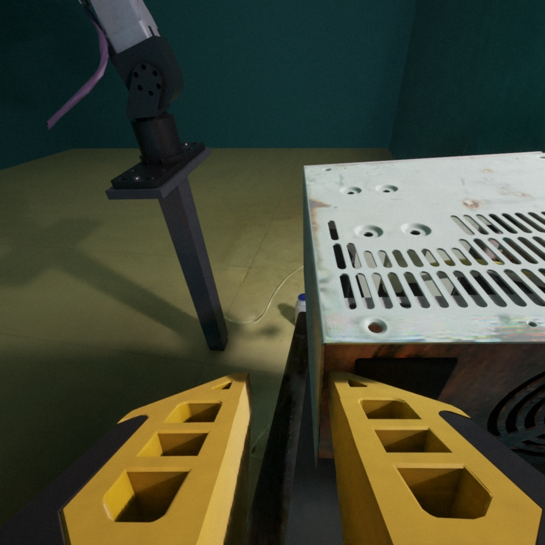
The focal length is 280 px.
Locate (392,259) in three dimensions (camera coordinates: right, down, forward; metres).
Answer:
(0.041, -0.004, 0.096)

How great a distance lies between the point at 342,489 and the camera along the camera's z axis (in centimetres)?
6.9

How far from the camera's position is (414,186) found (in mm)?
144

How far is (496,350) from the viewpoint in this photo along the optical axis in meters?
0.080

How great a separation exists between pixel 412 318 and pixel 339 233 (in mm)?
47

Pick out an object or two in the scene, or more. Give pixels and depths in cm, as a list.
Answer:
- slotted metal cover (428, 195): 13.4 cm

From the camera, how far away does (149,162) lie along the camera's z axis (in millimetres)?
422

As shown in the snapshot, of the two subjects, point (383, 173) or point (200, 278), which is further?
point (200, 278)

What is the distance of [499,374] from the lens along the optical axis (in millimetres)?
86

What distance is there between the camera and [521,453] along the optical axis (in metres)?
0.115

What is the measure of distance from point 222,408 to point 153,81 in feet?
1.367

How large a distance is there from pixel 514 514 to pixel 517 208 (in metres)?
0.123

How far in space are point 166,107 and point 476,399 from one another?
488 millimetres

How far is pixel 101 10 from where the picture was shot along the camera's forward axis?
32.2cm

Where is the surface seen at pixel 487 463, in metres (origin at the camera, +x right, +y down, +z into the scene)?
(0.034, 0.030, 0.045)

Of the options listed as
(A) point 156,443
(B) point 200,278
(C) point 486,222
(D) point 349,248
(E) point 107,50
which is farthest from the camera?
(B) point 200,278

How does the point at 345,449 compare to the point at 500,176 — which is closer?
the point at 345,449

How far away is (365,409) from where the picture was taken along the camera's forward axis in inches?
2.74
